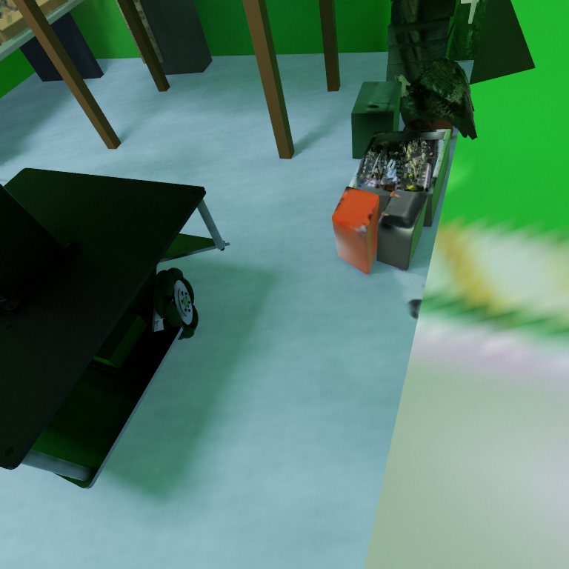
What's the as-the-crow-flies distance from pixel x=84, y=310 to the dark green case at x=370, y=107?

Close to 38.0 inches.

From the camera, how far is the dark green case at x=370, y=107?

44.3 inches from the camera.

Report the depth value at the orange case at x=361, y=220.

Estimated at 34.4 inches.

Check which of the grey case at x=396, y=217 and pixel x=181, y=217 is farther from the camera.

I think the grey case at x=396, y=217.

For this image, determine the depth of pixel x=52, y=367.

Estimated at 22.7 inches.

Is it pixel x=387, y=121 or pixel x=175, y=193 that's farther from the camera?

The more distant is pixel x=387, y=121.

